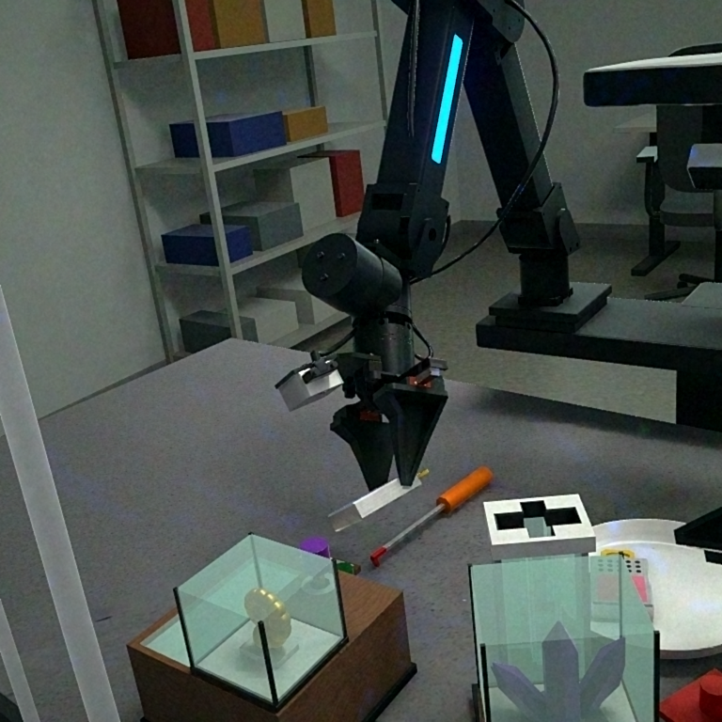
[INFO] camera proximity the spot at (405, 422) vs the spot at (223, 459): the spot at (405, 422)
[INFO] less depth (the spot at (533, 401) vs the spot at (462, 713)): the spot at (462, 713)
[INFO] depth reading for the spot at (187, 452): 114.0 cm
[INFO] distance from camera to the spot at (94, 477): 110.4 cm
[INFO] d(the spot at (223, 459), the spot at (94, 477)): 16.5 cm
